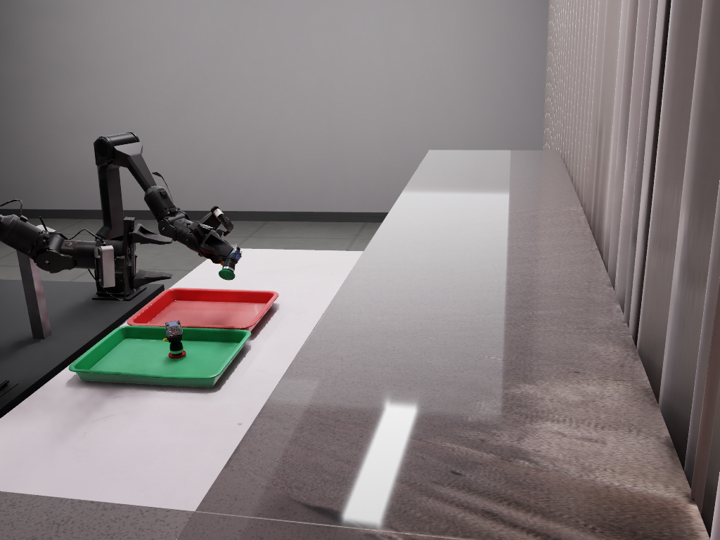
### The red tray seen at (x=228, y=311) — depth?
1.83 metres

### Using depth, how far is the green tray seen at (x=148, y=363) from the green button seen at (x=235, y=255)?
0.30 metres

### I want to know how far the green button seen at (x=235, y=255) is from the camera.
1.64 metres

